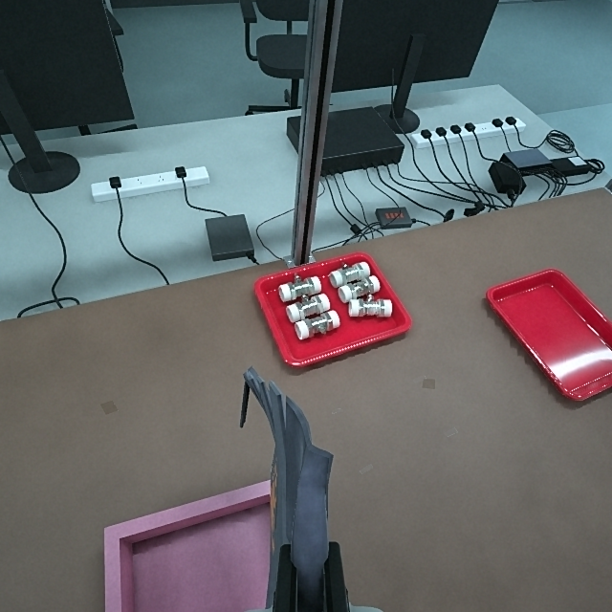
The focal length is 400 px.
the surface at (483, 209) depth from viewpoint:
130.8 cm
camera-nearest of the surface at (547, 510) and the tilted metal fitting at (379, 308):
the surface at (547, 510)
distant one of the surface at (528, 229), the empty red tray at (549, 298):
the surface at (528, 229)
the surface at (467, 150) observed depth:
151.1 cm
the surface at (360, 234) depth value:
117.8 cm
